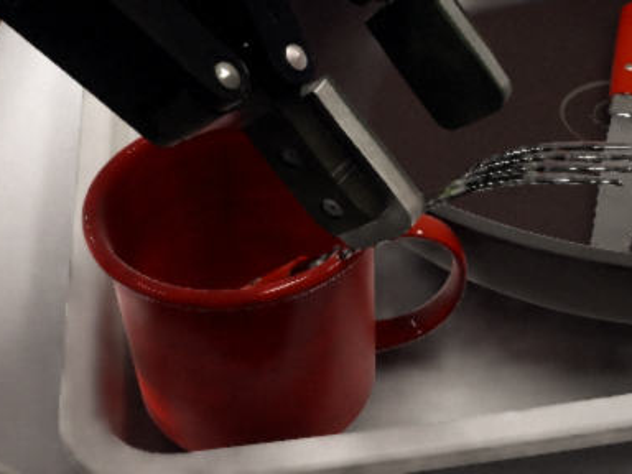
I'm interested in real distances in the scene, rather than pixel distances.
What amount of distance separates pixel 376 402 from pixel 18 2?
196 mm

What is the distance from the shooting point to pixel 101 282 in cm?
35.1

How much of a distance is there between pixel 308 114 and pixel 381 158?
0.059 ft

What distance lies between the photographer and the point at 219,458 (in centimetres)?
28.9

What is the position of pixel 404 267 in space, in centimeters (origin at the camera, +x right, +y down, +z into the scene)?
(3.4, 1.2, 38.6)

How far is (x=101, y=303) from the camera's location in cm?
34.3

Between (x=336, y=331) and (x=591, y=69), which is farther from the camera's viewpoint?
(x=591, y=69)

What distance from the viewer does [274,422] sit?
12.00 inches

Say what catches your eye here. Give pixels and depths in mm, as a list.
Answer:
- fork [483,170]: 239 mm
- knife [622,112]: 436 mm

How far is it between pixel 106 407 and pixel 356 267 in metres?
0.092

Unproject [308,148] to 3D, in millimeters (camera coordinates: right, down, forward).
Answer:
(-2, -18, 206)

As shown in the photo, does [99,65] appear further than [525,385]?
No

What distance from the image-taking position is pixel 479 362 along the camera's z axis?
347mm

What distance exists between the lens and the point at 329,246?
350 mm

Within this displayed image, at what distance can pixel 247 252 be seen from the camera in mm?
365

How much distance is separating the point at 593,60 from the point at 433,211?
0.205 metres

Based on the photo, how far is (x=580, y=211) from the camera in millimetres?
399
